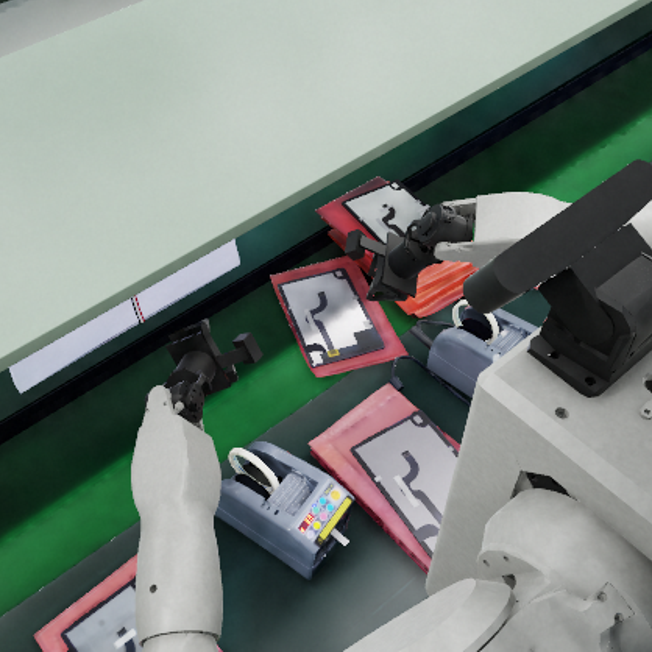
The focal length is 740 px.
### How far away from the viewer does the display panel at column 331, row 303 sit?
About 5 feet

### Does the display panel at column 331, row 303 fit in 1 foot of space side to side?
Yes

